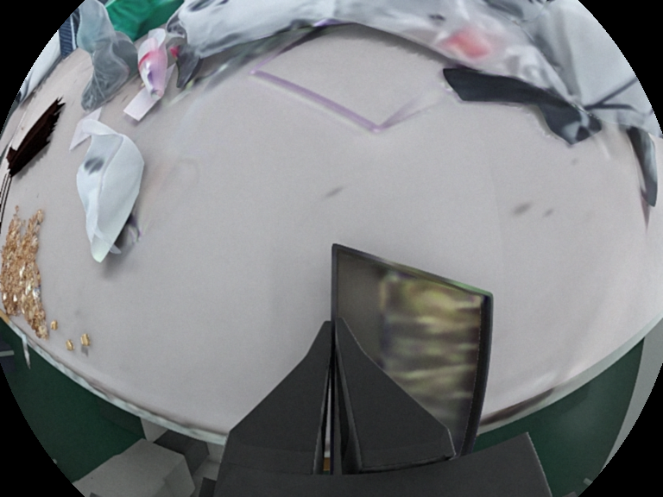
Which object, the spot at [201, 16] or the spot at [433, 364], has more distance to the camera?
the spot at [201, 16]
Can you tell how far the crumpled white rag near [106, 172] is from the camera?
124 millimetres
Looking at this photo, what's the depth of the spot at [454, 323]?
113 millimetres
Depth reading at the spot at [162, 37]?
157 millimetres
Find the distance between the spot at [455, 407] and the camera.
105 millimetres
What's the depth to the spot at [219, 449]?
554 millimetres
